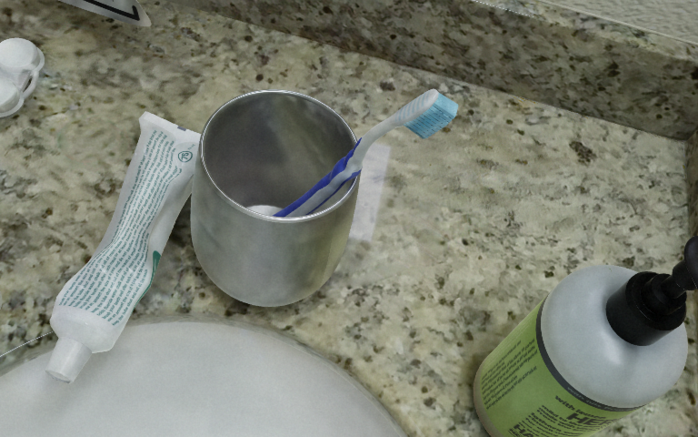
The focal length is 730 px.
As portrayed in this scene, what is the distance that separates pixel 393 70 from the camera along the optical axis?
0.546 meters

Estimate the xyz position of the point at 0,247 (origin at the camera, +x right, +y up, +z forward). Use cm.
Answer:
(-20.1, -1.6, 42.2)

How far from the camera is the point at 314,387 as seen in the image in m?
0.481

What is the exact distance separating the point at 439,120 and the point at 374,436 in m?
0.252

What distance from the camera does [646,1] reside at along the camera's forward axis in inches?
19.10

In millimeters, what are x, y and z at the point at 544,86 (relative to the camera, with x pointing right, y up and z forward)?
(144, 97, 540)

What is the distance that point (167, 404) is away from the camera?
1.589 feet

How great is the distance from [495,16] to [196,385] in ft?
1.044

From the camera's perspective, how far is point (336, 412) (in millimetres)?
483

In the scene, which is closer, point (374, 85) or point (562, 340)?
point (562, 340)

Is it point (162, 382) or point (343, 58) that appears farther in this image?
point (343, 58)

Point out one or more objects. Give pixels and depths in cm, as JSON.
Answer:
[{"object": "toothbrush", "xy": [423, 110], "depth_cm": 29.5}, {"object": "white toothpaste tube", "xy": [174, 149], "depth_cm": 44.6}]

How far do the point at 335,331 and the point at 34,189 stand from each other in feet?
0.661

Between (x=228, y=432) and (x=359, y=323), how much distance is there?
5.25 inches

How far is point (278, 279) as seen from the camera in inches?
14.83

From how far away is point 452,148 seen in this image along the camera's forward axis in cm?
51.8

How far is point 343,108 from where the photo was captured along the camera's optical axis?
51.9cm

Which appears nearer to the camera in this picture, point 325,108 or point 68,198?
point 325,108
